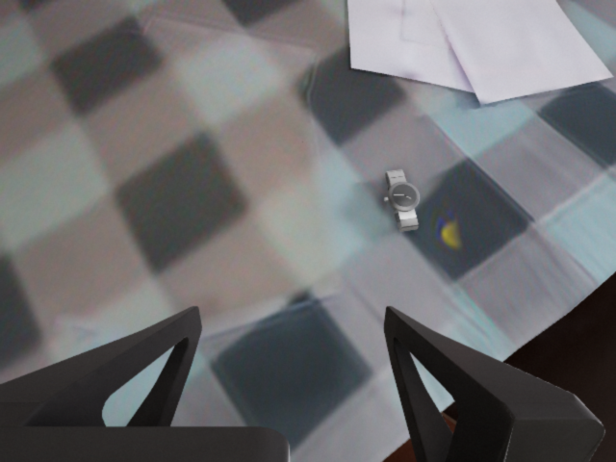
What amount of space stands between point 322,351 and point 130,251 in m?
0.209

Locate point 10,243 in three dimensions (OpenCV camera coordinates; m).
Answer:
(-0.292, 0.013, 0.273)

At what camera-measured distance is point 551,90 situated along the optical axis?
1.116 ft

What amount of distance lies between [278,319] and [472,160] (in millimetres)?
265

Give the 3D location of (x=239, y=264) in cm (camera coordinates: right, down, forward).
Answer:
(-6.7, 3.3, 27.3)

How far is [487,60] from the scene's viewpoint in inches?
13.26

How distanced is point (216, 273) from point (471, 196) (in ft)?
0.896

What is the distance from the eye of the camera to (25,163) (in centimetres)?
29.7

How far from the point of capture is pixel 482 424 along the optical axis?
64 mm

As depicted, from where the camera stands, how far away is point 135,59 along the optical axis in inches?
13.37

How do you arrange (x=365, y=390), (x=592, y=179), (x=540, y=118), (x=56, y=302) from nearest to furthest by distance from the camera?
1. (x=365, y=390)
2. (x=56, y=302)
3. (x=592, y=179)
4. (x=540, y=118)

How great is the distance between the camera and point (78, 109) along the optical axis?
318 mm

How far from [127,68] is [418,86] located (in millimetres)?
347

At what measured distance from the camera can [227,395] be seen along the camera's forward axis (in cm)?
24.0

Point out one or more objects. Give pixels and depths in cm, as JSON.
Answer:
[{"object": "paper sheet", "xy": [531, 58], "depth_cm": 35.3}, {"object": "white paper", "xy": [374, 32], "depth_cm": 34.3}]

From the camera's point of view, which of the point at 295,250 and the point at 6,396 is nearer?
the point at 6,396

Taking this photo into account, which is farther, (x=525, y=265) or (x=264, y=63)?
(x=264, y=63)

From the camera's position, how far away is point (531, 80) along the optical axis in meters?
0.336
